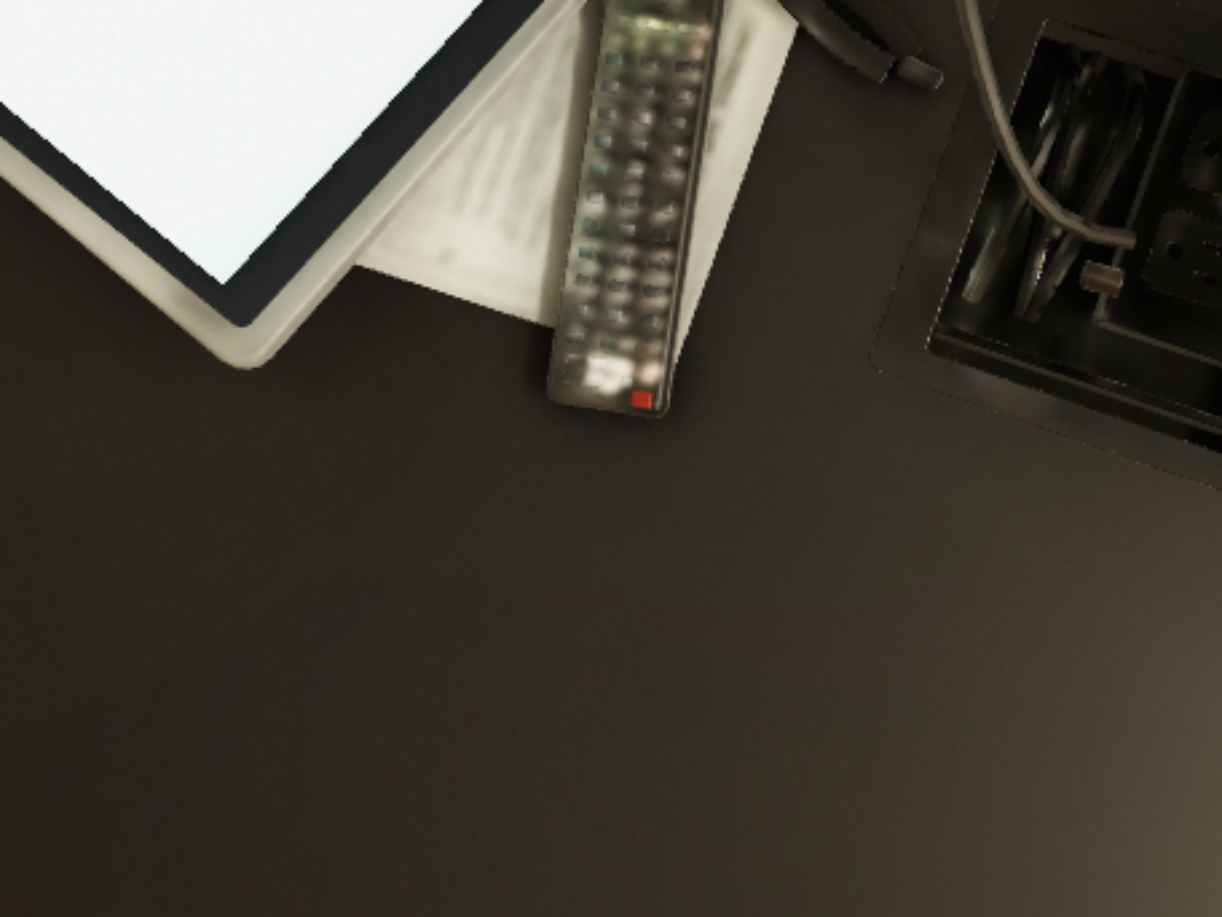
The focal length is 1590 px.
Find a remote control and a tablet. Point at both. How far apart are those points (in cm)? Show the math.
Remote control: at (647, 266), depth ≈ 59.8 cm
Tablet: at (188, 63), depth ≈ 58.5 cm
Offset in the image plane ≈ 18.5 cm
Depth offset = 59.8 − 58.5 = 1.3 cm
Total distance = √(offset in the image plane² + depth offset²) = √(18.5² + 1.3²) = 18.5 cm
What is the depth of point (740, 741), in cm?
59.4
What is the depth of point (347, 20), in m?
0.588
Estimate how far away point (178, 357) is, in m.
0.647
